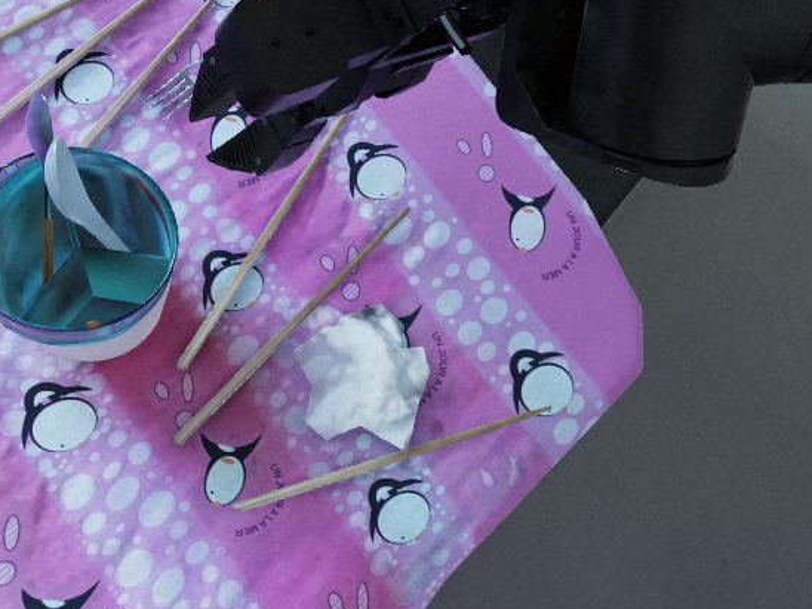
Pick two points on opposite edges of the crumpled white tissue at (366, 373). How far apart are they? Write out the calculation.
Actual size ≈ 8.8 cm
Endpoints: (301, 365), (426, 382)
Apparent size = √((426 - 301)² + (382 - 365)²) = 126 px
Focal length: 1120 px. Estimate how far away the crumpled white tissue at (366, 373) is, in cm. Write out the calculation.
Depth = focal length · actual size / apparent size = 1120 · 8.8 / 126 = 78.2 cm
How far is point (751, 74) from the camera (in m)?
0.473
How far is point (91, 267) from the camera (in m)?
0.722
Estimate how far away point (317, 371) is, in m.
0.780
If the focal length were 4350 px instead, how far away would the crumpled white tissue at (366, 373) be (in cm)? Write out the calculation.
Depth = focal length · actual size / apparent size = 4350 · 8.8 / 126 = 303.8 cm
